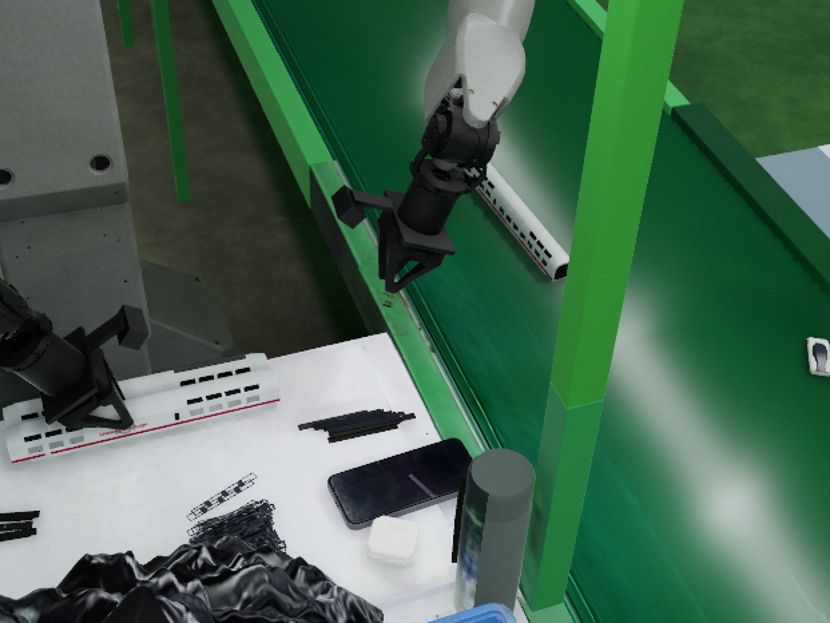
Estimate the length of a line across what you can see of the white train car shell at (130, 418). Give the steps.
Real span ≈ 30.2 cm
Opposite edges: (6, 446), (279, 385)
Span in pixels = √((279 − 6)² + (446 − 385)²) = 280 px
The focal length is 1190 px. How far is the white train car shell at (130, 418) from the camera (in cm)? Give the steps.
Depth = focal length × real span / span in pixels = 1190 × 30.2 / 280 = 128.3 cm
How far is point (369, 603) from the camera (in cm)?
121.3
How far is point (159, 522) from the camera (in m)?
1.303
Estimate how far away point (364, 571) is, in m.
1.279
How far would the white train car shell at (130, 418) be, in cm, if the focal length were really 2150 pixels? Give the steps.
Depth = focal length × real span / span in pixels = 2150 × 30.2 / 280 = 231.9 cm
